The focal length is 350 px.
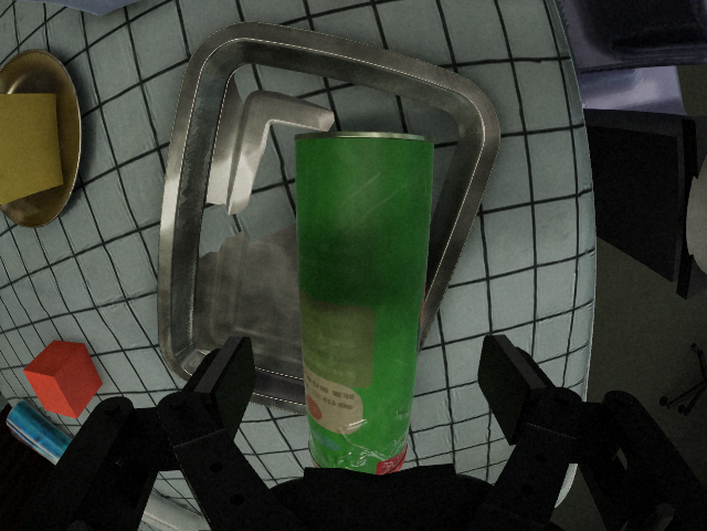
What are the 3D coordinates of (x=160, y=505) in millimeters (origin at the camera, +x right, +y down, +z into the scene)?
(-247, 307, 331)

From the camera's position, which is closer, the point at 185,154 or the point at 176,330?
the point at 185,154

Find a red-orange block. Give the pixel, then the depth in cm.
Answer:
[69,365], 22.7 cm

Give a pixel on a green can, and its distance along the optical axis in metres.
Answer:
[351, 242], 0.145 metres

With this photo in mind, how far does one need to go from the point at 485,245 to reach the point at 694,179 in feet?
0.692

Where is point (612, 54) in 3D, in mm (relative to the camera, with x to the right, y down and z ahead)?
(303, -246, 280)

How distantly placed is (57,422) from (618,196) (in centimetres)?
71.9

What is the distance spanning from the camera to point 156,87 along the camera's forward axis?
0.583ft

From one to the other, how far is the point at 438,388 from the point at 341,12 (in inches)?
10.82

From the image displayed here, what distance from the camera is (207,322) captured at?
241 mm

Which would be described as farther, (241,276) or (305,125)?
(241,276)

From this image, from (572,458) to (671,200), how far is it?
290mm

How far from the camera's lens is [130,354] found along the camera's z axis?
256 millimetres

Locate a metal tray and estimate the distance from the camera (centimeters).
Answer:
(200, 304), 23.5 centimeters

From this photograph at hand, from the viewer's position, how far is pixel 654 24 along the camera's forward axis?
0.192m

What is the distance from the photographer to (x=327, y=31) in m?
0.169

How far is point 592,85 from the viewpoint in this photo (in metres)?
0.479

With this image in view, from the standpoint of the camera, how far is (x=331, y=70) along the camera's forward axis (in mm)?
173

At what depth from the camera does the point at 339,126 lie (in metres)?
0.191

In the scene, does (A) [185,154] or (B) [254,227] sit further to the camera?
(B) [254,227]
